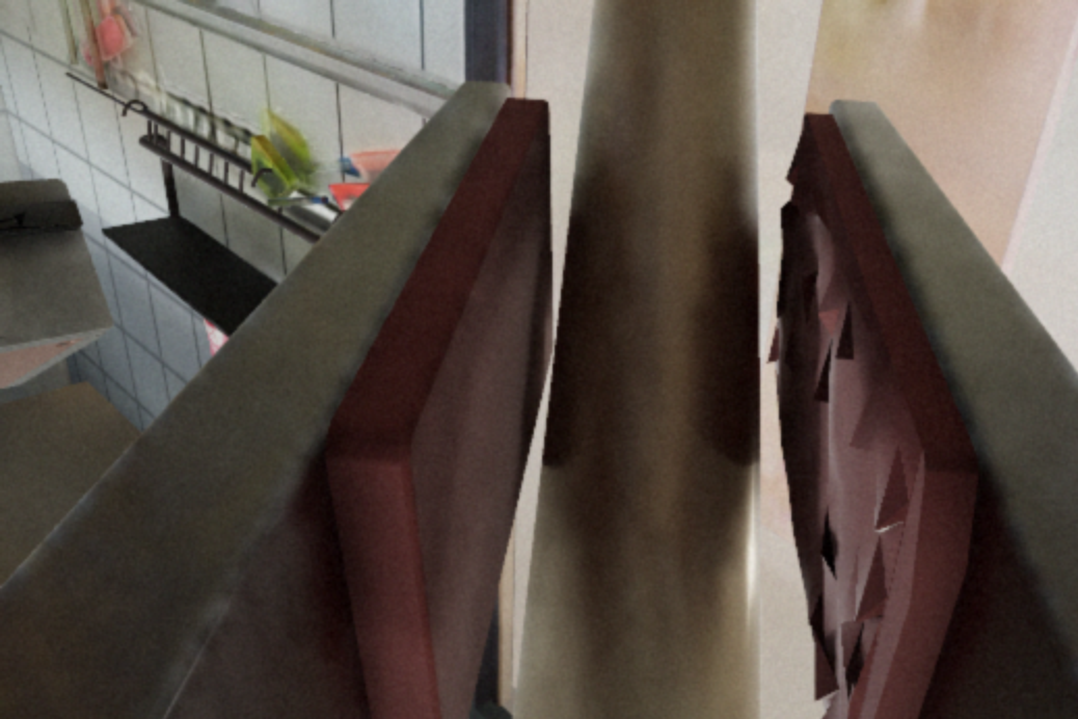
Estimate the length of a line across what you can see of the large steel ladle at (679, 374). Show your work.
True size: about 1.5 cm
Endpoints: (552, 374), (759, 374)
Apparent size = 759 - 552 = 207 px
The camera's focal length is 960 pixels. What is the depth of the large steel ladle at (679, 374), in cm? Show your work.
Depth = focal length * true size / apparent size = 960 * 1.5 / 207 = 7.0 cm
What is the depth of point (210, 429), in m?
0.03
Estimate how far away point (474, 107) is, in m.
0.07
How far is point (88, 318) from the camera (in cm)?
26.3
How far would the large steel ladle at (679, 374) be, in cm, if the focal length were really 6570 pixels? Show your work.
Depth = focal length * true size / apparent size = 6570 * 1.5 / 207 = 47.6 cm
